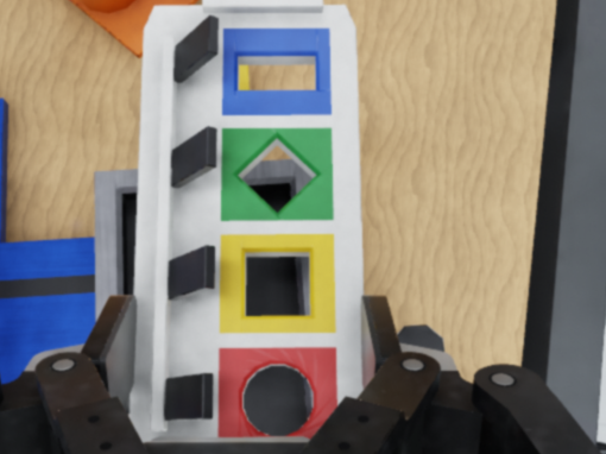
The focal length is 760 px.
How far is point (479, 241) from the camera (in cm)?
34.0
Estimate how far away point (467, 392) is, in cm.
16.6
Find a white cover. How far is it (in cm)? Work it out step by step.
Location: (194, 64)
Endpoints: (136, 219), (360, 219)
Size in pixels = 360 − 136 = 224 px
Actual size ≈ 6.3 cm
Depth = focal length × actual size / size in pixels = 760 × 6.3 / 224 = 21.4 cm
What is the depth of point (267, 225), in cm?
21.5
